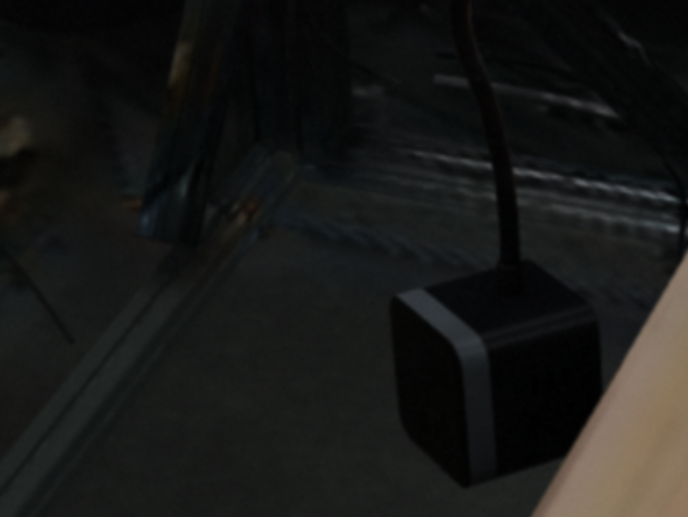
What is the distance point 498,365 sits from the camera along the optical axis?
0.81 m

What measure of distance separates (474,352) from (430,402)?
0.04 metres

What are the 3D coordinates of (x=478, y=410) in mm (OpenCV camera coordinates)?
(47, 53, 818)

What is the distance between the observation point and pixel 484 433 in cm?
82.3

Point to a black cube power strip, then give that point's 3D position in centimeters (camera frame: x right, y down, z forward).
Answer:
(501, 340), at (5.5, 2.9, 81.5)

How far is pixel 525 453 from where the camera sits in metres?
0.83

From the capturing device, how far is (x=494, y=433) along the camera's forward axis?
82.4 cm

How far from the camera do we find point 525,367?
82.0cm

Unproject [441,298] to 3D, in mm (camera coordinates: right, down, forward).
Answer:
(35, 15, 844)

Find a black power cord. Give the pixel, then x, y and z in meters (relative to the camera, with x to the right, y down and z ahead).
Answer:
(470, 50), at (0.042, -0.069, 0.778)

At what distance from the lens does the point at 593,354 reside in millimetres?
830

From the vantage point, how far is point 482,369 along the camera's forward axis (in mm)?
812

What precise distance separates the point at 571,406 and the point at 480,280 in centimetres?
5.8

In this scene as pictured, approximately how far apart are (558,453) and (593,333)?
0.155 feet

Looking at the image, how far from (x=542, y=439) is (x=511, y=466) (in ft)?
0.05

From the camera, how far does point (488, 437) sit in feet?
2.70
